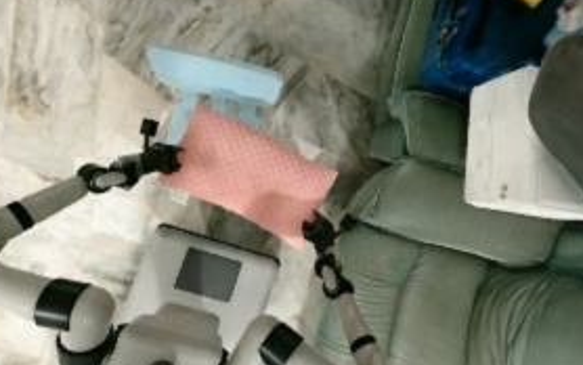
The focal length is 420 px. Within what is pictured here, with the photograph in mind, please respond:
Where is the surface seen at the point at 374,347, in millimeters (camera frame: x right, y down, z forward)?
(190, 363, 923)

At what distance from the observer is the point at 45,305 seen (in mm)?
787

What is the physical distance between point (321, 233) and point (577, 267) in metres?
0.819

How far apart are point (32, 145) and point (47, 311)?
3.802 feet

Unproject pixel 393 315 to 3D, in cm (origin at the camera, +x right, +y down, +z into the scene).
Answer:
(35.1, 44.5, 138.9)

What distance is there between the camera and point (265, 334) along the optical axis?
0.873m

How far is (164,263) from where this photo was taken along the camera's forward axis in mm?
1549

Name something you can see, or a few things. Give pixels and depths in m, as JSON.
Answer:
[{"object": "pink pillow", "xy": [273, 170], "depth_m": 1.167}, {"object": "suitcase", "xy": [464, 55], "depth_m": 1.168}]

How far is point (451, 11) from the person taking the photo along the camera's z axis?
1.257 m

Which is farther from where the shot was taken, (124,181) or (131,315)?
(131,315)

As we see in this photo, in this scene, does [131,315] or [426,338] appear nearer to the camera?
[426,338]

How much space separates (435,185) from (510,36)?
484 millimetres

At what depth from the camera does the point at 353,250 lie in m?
1.381

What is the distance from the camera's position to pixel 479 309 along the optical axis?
1.389 m

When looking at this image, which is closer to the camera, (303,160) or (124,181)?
(124,181)

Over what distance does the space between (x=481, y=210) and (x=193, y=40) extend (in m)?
1.336

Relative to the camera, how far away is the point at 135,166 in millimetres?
1049

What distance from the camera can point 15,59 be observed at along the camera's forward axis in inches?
68.97
